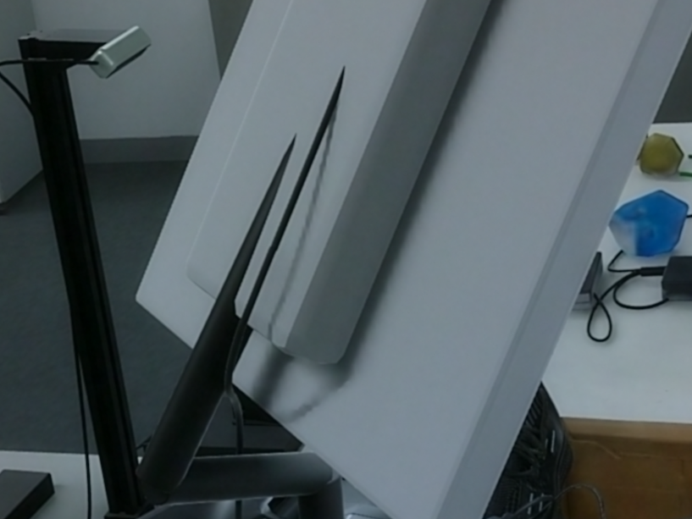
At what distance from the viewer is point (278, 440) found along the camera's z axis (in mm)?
2076

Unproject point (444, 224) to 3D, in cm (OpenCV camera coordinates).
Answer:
(4.2, -1.5, 74.3)

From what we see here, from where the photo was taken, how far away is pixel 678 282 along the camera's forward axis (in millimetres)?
2329

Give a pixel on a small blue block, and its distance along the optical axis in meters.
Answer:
(646, 234), 2.480 meters

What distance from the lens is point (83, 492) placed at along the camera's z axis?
207.9 cm

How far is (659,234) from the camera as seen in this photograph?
247.4 cm

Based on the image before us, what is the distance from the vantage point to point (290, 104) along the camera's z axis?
0.810m

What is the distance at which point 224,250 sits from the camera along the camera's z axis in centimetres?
82.4

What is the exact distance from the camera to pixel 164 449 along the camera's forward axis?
31.92 inches

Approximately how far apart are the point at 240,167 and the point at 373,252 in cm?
10.1

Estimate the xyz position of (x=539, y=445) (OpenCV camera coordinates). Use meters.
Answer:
(0.178, 0.171, 1.611)

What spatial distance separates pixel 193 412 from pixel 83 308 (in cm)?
101.2

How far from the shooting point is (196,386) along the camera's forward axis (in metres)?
0.807

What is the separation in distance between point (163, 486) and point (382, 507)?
13.4 centimetres

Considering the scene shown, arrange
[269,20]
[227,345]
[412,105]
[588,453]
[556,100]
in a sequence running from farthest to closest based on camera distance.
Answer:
[588,453] > [269,20] > [227,345] > [412,105] > [556,100]

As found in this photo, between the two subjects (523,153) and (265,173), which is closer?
(523,153)

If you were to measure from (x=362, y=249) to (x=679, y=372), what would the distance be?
1453 millimetres
